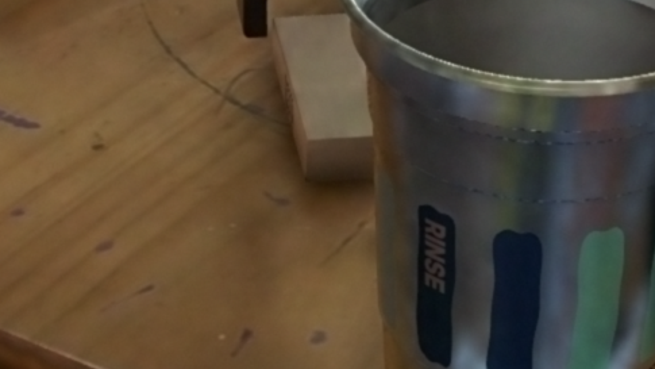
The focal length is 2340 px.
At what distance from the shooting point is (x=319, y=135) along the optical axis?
2.244 ft

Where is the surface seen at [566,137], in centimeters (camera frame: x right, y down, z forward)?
(5.2, -1.0, 50.8)

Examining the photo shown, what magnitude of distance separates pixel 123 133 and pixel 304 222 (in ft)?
0.24

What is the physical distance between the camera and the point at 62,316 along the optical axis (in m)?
0.63

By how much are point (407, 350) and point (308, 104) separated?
0.15 m

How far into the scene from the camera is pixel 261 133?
71.4cm

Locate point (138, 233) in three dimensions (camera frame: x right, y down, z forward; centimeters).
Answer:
(-5.4, 1.4, 66.7)

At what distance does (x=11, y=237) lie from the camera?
665 millimetres

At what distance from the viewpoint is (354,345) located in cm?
62.4

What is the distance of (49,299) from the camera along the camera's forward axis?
0.64m

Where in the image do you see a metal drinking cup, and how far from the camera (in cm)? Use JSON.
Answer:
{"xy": [508, 242], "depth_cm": 53.0}

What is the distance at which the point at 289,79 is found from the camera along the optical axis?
71.2 cm

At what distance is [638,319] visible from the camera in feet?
1.81

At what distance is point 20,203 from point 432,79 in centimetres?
20.6

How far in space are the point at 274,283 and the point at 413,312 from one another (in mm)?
96
